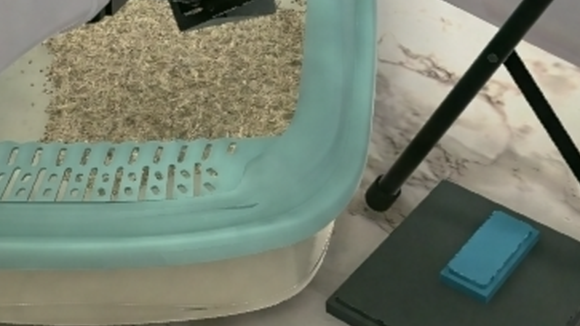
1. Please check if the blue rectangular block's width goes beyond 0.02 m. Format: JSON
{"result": true}
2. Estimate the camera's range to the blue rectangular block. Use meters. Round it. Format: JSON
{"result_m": 0.70}
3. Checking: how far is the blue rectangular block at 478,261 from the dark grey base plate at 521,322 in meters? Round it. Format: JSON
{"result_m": 0.04}
